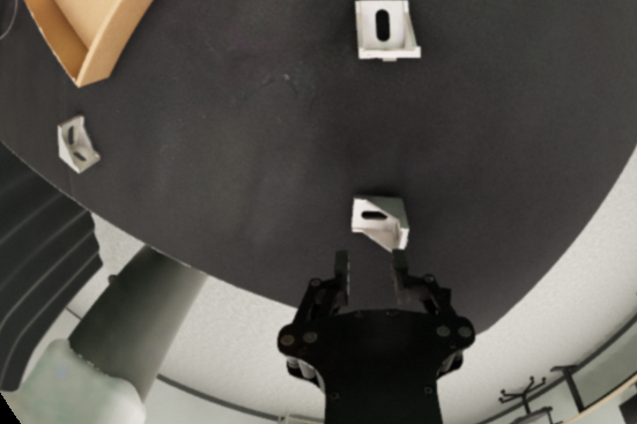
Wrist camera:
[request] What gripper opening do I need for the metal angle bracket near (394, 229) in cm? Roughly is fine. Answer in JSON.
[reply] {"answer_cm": 4}
